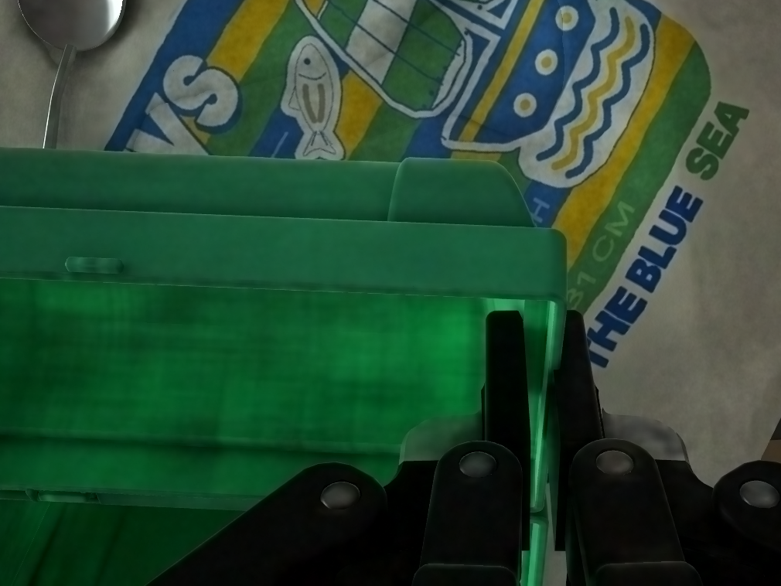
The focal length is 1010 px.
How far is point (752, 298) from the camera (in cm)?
30.6
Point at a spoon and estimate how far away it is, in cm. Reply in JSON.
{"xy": [66, 11], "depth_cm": 32.6}
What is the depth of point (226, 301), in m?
0.21
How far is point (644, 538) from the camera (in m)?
0.12
